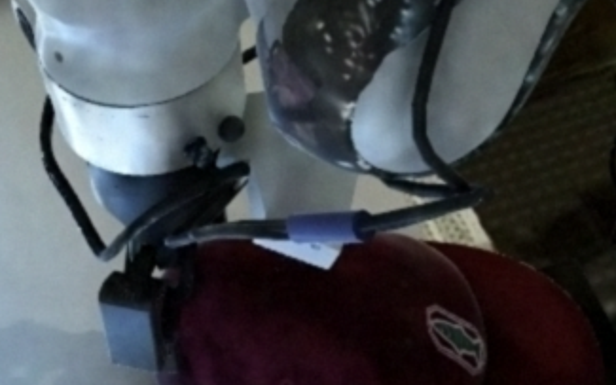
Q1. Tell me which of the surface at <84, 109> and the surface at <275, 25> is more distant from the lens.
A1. The surface at <84, 109>

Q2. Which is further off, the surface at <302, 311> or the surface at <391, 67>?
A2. The surface at <302, 311>

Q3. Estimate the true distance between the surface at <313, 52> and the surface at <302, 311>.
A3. 252 millimeters

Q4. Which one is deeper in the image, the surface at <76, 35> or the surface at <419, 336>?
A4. The surface at <419, 336>

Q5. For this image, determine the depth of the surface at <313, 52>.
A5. 373 millimeters

